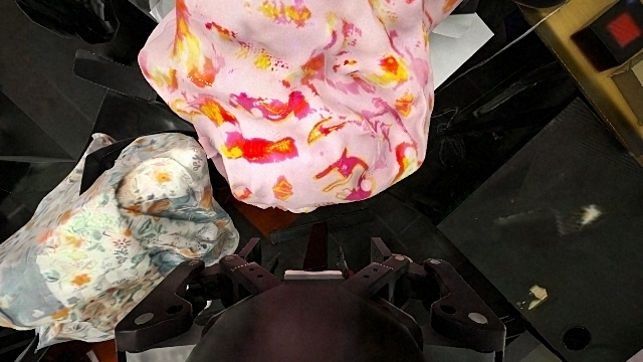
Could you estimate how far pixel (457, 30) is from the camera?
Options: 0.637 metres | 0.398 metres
0.637 metres
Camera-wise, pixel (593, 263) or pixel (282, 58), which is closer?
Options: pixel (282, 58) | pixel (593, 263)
pixel (282, 58)
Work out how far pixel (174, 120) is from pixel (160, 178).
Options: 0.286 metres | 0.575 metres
0.575 metres
